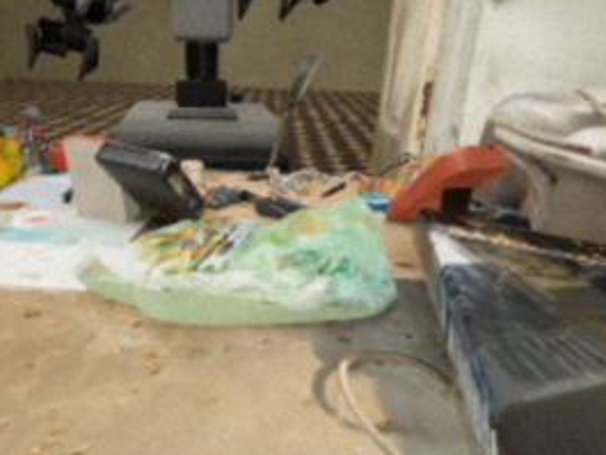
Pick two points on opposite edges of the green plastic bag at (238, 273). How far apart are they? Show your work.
Real span ≈ 36.6 cm
Edges: (102, 294), (386, 251)
Apparent span = √((386 - 102)² + (294 - 251)²) = 287 px
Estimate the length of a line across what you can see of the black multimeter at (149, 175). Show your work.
Real span ≈ 17.1 cm
Edges: (115, 141), (195, 221)
Apparent span = √((195 - 115)² + (221 - 141)²) = 113 px
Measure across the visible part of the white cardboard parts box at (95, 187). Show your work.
Real span ≈ 14.7 cm
Edges: (64, 139), (117, 221)
Apparent span = √((117 - 64)² + (221 - 139)²) = 98 px
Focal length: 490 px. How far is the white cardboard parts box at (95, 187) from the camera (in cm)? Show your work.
Distance = focal length · real span / apparent span = 490 · 14.7 / 98 = 73.5 cm
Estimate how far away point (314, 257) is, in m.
0.602
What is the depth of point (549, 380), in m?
0.344
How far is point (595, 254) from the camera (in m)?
0.580
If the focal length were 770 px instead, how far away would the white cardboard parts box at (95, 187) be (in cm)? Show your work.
Distance = focal length · real span / apparent span = 770 · 14.7 / 98 = 115.5 cm
